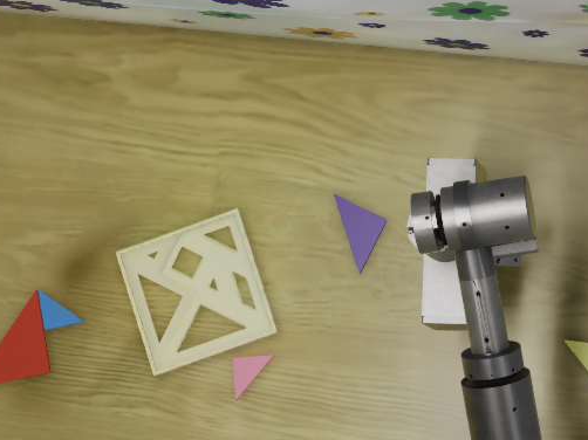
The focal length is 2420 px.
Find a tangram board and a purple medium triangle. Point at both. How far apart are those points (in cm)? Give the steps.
Tangram board: pixel (169, 358), depth: about 235.5 cm
Purple medium triangle: pixel (364, 222), depth: about 234.2 cm
Difference across the image: about 23.2 cm
Depth difference = 235.5 - 234.2 = 1.3 cm
Distance = sqrt(difference across the image^2 + depth difference^2) = sqrt(23.2^2 + 1.3^2) = 23.2 cm
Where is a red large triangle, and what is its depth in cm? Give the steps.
Position in the image: (29, 357)
Edges: (3, 339), (50, 370)
Size in the image = sqrt((50 - 3)^2 + (370 - 339)^2) = 56 px
True size: about 5.7 cm
Distance = focal length * true size / size in the image = 2420 * 5.7 / 56 = 246.3 cm
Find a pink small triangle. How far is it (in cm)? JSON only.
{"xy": [247, 376], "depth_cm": 233.9}
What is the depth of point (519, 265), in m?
2.218
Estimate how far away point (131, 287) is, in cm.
237.2
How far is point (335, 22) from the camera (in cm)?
223.9
